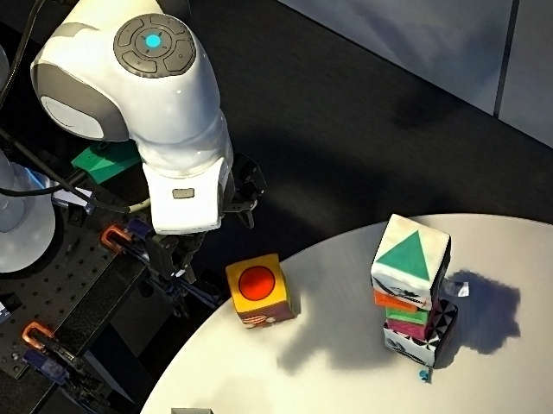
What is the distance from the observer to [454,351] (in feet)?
5.276

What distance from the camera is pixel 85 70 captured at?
99.0 cm

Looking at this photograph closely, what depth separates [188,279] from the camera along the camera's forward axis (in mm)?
1218

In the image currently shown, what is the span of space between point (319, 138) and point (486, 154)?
38.3cm

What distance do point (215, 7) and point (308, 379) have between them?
55.40 inches

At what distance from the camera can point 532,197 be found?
8.179 ft

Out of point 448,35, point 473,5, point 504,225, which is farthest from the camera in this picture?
point 448,35

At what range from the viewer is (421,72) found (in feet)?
8.561

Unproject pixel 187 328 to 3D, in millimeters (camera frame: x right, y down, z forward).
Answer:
(-184, 250, 2313)

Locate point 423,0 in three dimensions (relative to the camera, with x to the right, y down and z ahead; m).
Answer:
(0.308, -0.433, 2.345)

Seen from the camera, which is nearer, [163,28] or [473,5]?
[163,28]

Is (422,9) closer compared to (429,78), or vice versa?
(422,9)

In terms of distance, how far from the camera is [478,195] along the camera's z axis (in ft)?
8.228

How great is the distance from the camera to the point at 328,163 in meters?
2.578

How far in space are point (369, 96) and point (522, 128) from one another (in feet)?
1.192

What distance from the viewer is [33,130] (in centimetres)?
177.8

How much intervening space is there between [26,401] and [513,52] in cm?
124.8
